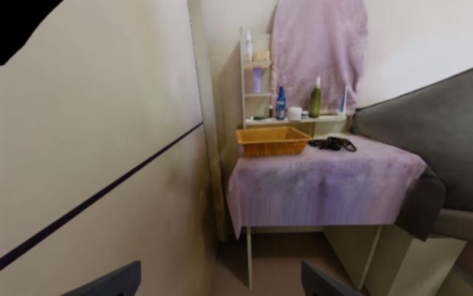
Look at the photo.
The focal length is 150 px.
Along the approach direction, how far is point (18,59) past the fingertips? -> 5.5 centimetres.
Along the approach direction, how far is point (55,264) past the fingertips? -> 7.0 centimetres.
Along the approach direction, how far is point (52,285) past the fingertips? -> 6.6 centimetres.
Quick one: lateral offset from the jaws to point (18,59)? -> Left 19.8 centimetres.
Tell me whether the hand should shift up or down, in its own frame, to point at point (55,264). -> Down.
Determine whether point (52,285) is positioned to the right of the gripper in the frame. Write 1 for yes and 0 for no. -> 0
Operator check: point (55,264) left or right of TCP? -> Left.
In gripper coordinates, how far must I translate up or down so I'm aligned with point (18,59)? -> Up 15.8 centimetres.
